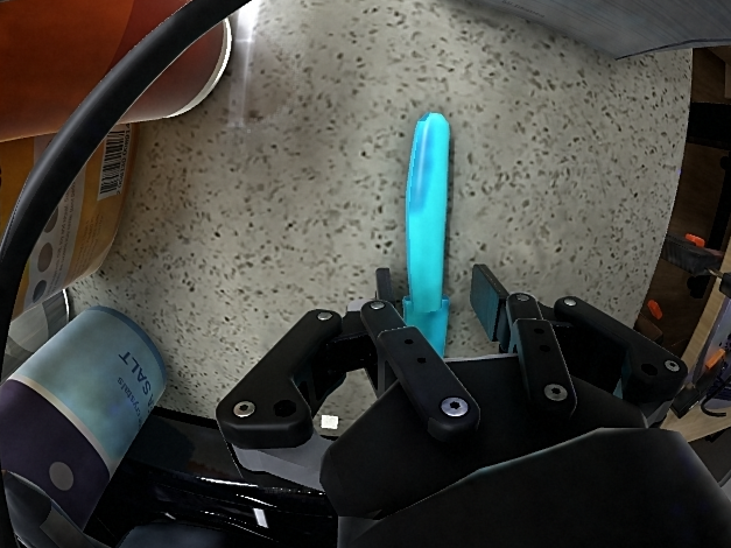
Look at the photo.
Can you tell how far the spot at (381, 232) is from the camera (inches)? The range from the camera to the spot at (381, 232) is 6.8 inches.
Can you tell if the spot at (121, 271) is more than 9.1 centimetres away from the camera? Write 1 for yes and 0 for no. 1
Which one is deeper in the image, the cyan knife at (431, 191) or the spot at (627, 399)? Out of the spot at (627, 399) and the cyan knife at (431, 191), the one further from the camera is the cyan knife at (431, 191).
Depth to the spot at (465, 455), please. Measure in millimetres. The range from the camera to the spot at (465, 455) is 65 millimetres.
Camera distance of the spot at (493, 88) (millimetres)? Along the camera's viewing axis, the spot at (493, 88) is 143 millimetres out.
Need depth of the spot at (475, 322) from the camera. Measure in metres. Seen from the camera, the spot at (475, 322) lies at a depth of 0.193 metres.
